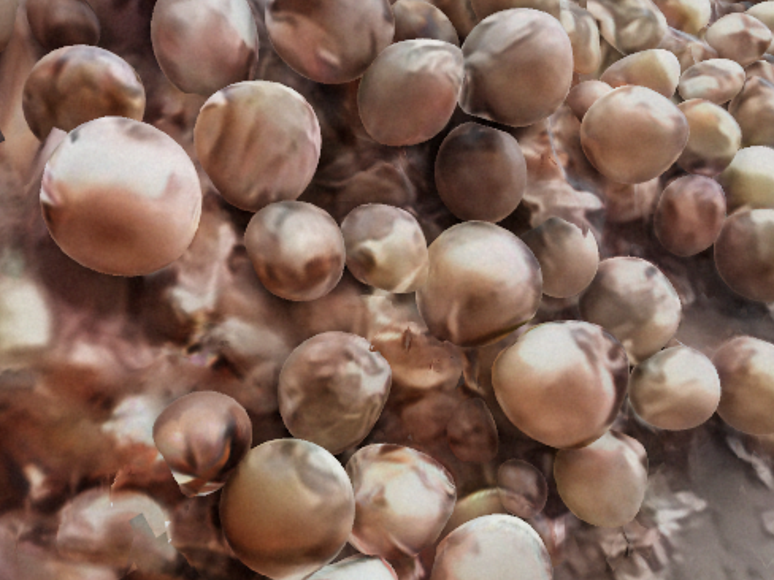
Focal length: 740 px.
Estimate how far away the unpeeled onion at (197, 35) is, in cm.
49.8
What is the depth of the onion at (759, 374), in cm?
59.8
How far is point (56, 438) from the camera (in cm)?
43.7
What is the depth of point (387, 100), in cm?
49.6
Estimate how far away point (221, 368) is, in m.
0.464
